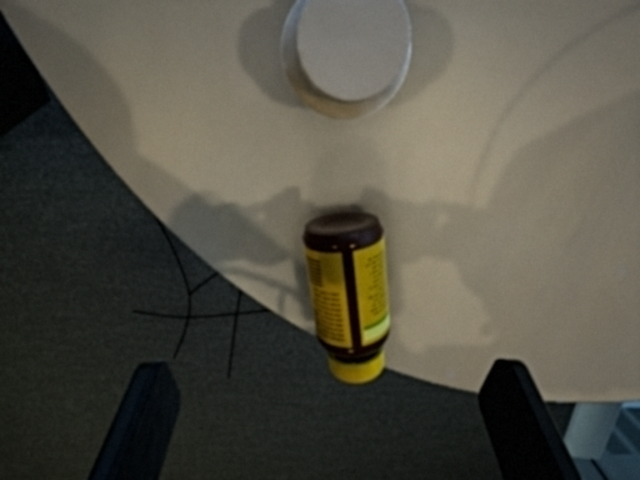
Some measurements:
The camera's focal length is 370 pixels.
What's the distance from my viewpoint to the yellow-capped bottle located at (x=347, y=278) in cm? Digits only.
20.8
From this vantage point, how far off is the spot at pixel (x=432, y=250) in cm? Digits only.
25.6
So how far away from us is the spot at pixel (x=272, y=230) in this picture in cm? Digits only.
25.0
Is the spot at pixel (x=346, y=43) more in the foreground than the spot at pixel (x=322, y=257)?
Yes.
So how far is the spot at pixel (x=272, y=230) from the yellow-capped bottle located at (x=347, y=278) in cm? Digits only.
7.0
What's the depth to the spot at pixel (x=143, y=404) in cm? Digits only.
8.3
